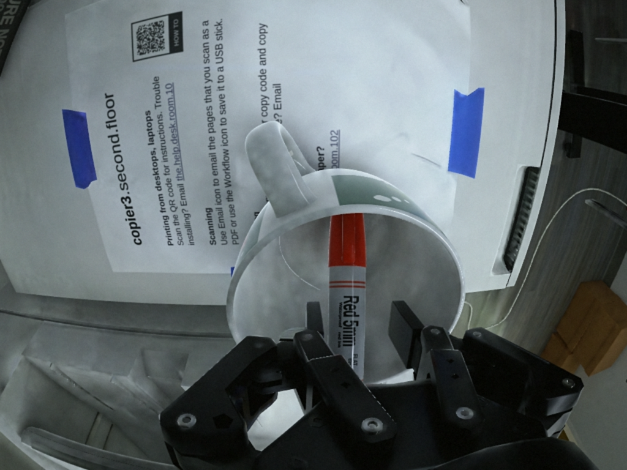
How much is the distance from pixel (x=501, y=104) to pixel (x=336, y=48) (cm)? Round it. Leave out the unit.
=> 12
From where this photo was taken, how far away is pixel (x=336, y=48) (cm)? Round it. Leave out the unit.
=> 16
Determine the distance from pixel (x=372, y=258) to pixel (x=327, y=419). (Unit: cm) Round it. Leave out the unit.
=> 16
